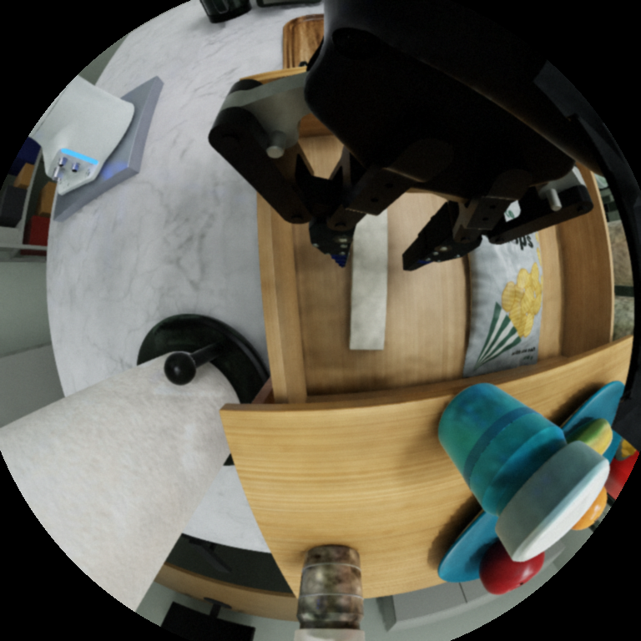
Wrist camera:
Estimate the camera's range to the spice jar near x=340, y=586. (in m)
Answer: 0.082
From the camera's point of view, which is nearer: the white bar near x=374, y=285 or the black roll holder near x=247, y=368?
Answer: white bar
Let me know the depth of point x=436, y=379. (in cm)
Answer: 21.0
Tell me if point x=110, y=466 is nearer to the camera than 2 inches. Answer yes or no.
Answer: no
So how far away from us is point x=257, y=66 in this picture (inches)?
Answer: 8.1
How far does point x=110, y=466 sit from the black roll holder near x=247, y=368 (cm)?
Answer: 17.8
